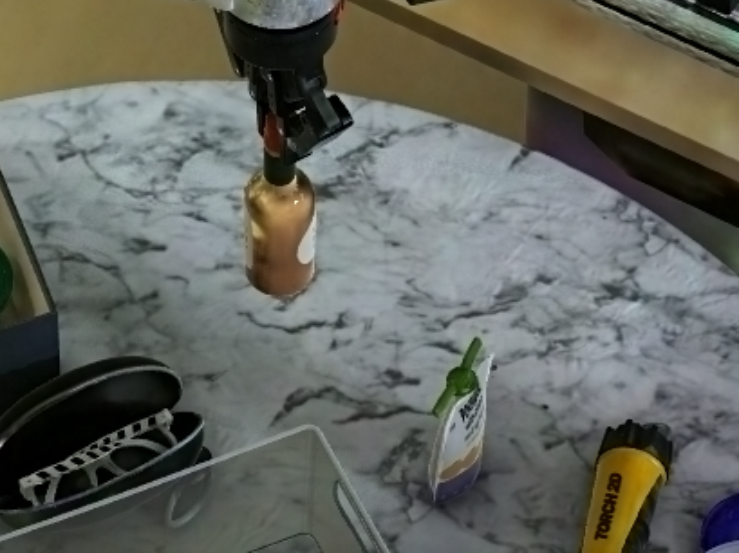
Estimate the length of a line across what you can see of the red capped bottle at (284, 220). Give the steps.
Physical size ≈ 4.9 cm
Opposite edges: (243, 220), (315, 220)
Size in pixels = 315 − 243 = 72 px
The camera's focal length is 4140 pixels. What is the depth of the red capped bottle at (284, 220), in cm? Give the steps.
Distance = focal length × physical size ÷ size in pixels = 4140 × 4.9 ÷ 72 = 281.8 cm
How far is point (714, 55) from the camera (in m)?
3.097
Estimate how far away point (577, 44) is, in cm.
312.8
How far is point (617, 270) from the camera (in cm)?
306.0
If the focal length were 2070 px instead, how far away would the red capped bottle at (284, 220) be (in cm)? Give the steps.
Distance = focal length × physical size ÷ size in pixels = 2070 × 4.9 ÷ 72 = 140.9 cm
